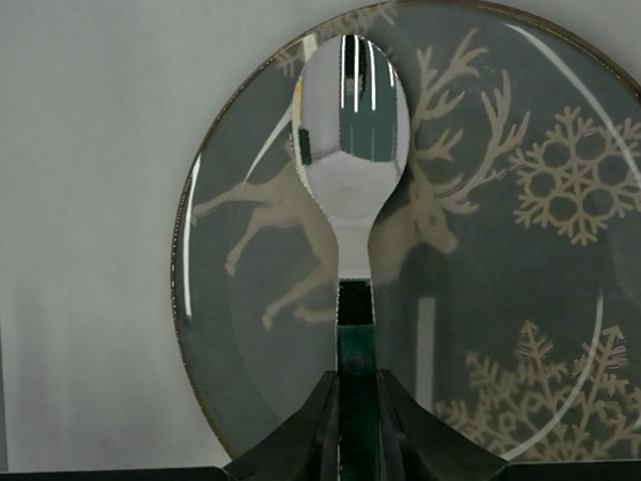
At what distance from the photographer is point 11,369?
1.099 feet

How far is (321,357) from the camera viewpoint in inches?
7.30

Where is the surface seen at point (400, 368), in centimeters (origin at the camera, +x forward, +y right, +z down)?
(16.6, 3.4, 5.4)

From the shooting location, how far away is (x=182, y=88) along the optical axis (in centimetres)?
23.9

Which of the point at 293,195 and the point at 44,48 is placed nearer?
the point at 293,195

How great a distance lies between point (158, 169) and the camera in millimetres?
249

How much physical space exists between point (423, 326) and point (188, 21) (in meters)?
0.199

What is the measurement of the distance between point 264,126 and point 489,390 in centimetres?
14.7

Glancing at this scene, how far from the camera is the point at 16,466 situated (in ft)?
1.098

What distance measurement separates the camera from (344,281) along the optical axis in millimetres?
139

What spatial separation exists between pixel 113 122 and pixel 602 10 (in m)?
0.253

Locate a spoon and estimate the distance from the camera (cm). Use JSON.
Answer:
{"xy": [343, 114], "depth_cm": 15.7}

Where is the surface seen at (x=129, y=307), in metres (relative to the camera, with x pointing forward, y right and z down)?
(0.263, -0.115, 0.042)

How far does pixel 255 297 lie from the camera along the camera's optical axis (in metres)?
0.204

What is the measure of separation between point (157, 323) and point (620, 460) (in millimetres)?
254

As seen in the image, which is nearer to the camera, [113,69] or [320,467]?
[320,467]

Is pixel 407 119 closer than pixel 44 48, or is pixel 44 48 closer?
pixel 407 119

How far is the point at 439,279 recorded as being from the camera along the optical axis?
0.158 meters
